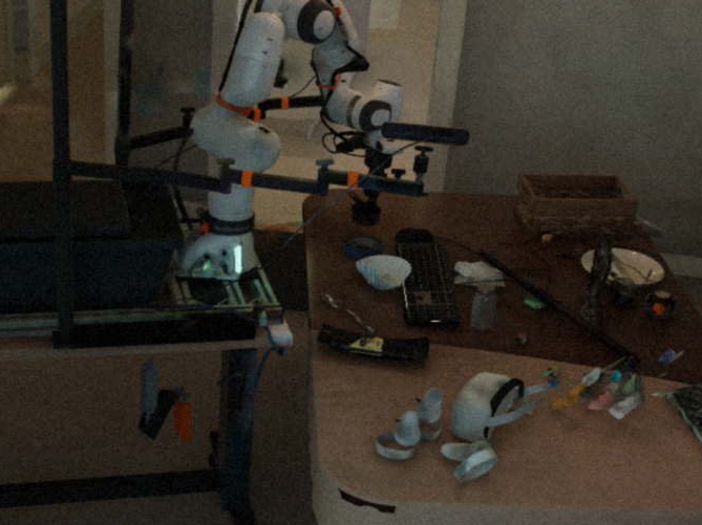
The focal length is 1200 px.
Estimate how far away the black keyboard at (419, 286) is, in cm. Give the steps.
Actual span ≈ 14.4 cm
Opposite edges: (399, 289), (453, 282)
Apparent span = √((453 - 399)² + (289 - 282)²) = 54 px
Distance = focal length × actual span / apparent span = 1200 × 14.4 / 54 = 320.0 cm
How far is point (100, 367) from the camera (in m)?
4.12
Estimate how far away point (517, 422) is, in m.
2.59
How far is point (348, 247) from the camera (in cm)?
326.1
